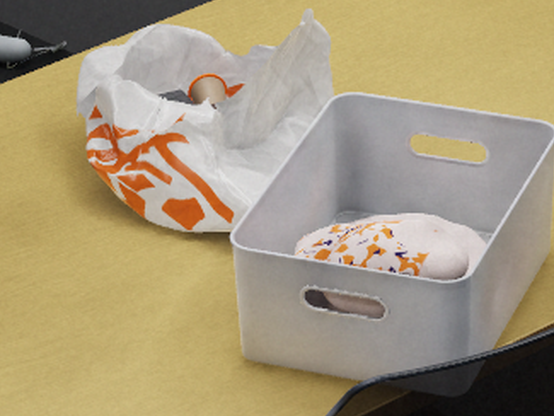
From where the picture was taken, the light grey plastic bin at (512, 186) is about 14.4 ft away.
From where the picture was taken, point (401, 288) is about 13.3 ft away.
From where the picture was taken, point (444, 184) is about 14.5 ft away.
